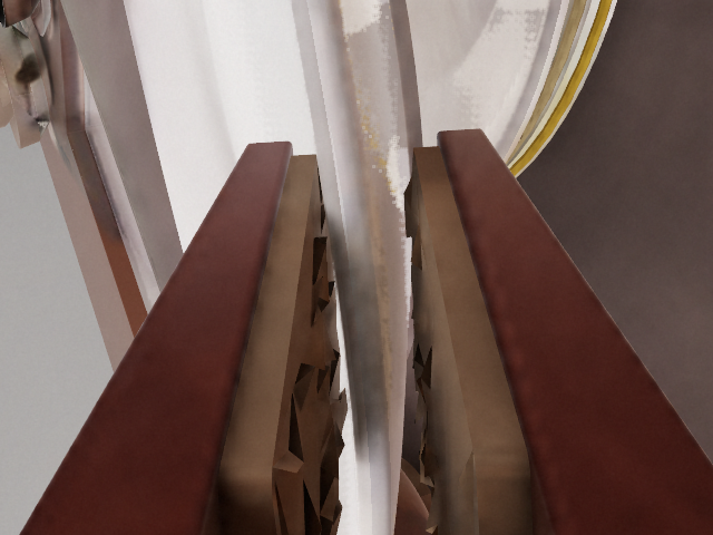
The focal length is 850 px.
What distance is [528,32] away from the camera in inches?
5.41

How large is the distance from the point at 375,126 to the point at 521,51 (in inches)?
3.45

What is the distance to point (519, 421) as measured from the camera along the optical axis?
1.27 inches

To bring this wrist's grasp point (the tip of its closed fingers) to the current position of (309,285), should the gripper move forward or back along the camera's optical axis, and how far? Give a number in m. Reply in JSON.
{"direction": "back", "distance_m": 0.023}

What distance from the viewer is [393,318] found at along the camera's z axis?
0.217ft

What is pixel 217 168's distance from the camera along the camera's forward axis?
0.197 metres

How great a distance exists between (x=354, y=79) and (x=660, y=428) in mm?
32

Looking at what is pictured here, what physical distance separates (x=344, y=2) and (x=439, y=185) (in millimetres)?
13

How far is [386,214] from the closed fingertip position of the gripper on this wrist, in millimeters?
8

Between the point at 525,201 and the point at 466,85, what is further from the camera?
the point at 466,85

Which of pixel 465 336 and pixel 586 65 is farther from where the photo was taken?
pixel 586 65

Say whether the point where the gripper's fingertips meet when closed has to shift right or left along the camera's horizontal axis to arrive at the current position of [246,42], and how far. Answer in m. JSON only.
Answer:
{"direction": "left", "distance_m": 0.020}

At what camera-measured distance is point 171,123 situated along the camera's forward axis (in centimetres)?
21.0

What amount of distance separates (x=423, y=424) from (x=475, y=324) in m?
0.026

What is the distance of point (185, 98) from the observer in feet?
0.663

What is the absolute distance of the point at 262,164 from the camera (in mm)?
61

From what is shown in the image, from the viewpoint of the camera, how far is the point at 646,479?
28mm

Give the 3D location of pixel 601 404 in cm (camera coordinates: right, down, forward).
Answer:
(0.9, 0.5, 3.2)

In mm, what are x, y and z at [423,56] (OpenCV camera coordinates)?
(15, -48, 194)

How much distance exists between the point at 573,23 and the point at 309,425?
0.109 meters

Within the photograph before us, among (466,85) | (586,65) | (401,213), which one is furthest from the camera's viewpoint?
(466,85)

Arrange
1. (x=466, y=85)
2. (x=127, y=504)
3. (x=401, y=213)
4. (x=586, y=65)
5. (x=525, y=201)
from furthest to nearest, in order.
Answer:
(x=466, y=85) → (x=586, y=65) → (x=401, y=213) → (x=525, y=201) → (x=127, y=504)

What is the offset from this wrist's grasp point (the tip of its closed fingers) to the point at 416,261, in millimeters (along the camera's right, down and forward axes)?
(3, -1, -15)

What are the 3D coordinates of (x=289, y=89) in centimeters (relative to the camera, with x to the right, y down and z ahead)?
(-1.0, -2.6, 12.3)

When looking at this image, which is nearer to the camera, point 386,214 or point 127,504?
point 127,504

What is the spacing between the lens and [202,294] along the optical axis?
0.139 ft

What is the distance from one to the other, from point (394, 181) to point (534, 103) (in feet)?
0.241
